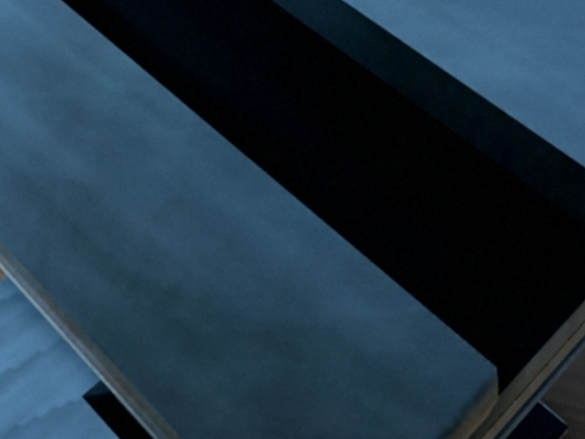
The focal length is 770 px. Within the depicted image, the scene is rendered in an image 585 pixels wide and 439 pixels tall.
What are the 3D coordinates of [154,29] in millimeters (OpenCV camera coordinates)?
(-7, -10, 41)

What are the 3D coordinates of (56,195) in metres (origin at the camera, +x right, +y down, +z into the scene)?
(-0.008, -0.001, 0.026)

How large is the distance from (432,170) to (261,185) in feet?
0.039

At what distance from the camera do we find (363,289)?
0.079 ft

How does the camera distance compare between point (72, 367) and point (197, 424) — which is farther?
point (72, 367)

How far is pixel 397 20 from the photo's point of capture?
0.030 meters

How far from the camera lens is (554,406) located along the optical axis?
0.549ft

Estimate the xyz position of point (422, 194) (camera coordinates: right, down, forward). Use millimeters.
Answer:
(6, -1, 35)

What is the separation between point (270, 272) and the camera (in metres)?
0.025

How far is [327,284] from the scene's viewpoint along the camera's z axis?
24mm

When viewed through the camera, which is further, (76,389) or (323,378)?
(76,389)

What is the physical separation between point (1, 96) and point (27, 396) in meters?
0.022

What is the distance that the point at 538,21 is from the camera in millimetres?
29

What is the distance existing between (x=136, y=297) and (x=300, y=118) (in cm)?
1.6

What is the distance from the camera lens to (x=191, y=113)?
0.028 meters

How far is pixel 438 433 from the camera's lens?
22 millimetres

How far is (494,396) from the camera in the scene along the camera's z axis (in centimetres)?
2.2

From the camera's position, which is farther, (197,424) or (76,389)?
(76,389)

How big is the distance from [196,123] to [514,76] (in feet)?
0.038
